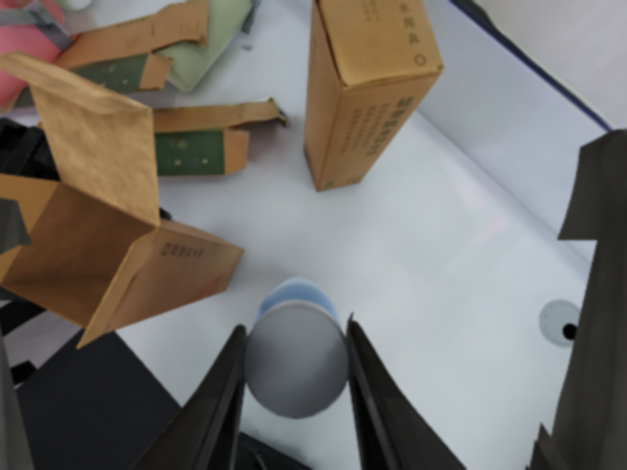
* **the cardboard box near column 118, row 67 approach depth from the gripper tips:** 30.4cm
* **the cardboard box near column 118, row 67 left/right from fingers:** Left 21.6cm
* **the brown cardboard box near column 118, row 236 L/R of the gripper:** Left
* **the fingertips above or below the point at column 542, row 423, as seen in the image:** Above
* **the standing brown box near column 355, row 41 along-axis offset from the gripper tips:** 12.1cm
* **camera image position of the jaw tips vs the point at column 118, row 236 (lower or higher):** Lower
